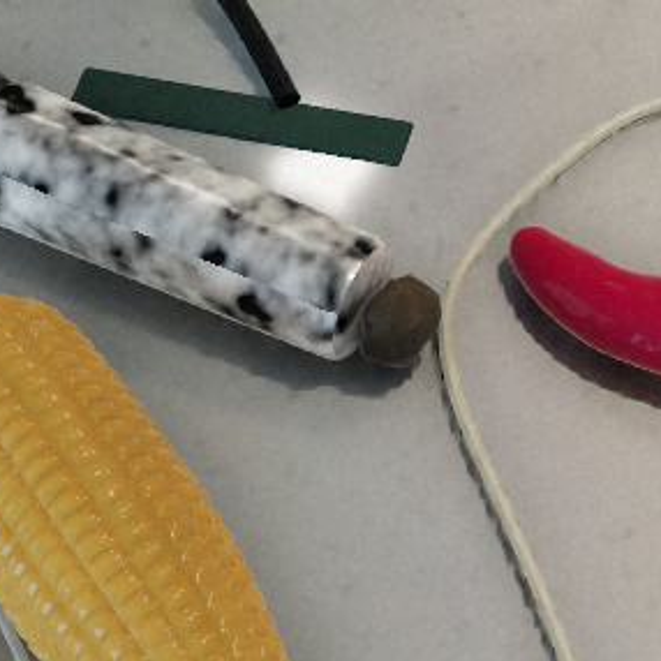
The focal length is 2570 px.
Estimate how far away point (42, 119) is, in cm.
52.2
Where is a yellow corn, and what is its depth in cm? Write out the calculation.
Pixel: (72, 588)
Endpoints: (8, 617), (200, 488)
Size in pixels = sqrt((200 - 8)^2 + (617 - 488)^2) = 231 px
True size: about 4.2 cm
Depth = focal length * true size / size in pixels = 2570 * 4.2 / 231 = 46.7 cm
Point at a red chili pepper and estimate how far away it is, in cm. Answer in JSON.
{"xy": [620, 310], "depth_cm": 49.2}
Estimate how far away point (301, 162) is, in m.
0.545
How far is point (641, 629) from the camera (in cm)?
47.4
